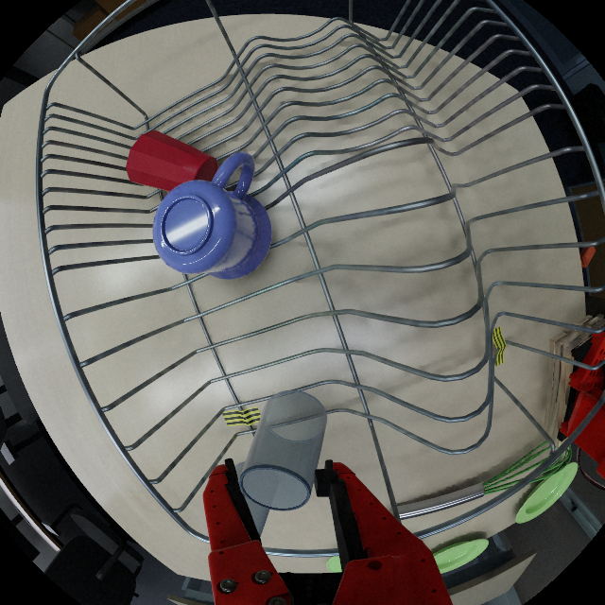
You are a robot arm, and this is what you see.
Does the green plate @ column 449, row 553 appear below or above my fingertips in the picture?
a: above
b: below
b
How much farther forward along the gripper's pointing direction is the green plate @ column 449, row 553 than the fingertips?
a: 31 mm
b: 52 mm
b
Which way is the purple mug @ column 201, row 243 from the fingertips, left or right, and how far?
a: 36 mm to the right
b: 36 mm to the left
b
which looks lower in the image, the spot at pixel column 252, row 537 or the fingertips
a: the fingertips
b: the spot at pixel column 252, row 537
b
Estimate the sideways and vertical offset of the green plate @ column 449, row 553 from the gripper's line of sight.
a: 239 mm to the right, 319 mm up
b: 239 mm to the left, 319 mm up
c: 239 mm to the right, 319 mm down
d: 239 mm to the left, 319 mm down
c
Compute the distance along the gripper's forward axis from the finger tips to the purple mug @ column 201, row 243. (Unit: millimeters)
6 mm
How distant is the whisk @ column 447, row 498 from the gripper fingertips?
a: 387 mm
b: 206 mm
b
